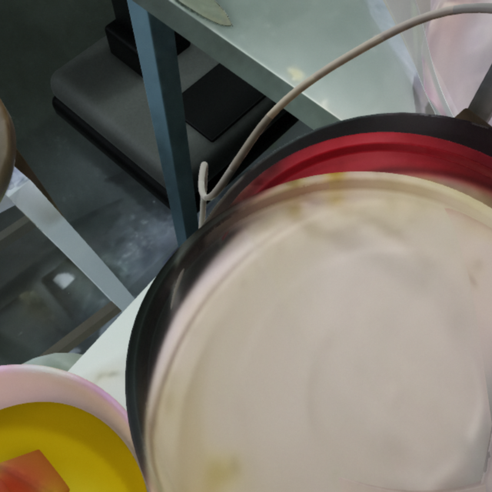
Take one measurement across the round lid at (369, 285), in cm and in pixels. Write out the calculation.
Real span: about 16.9 cm
Opposite edges: (369, 171), (369, 485)
Span in the image = 485 - 171 = 314 px
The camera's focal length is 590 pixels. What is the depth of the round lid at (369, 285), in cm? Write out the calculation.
Depth = focal length * real span / span in the image = 590 * 16.9 / 314 = 31.8 cm
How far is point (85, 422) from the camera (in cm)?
51.2
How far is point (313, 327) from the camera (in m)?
0.305
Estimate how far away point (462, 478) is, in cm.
27.1
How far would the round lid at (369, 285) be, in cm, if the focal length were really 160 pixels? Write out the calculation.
Depth = focal length * real span / span in the image = 160 * 16.9 / 314 = 8.6 cm
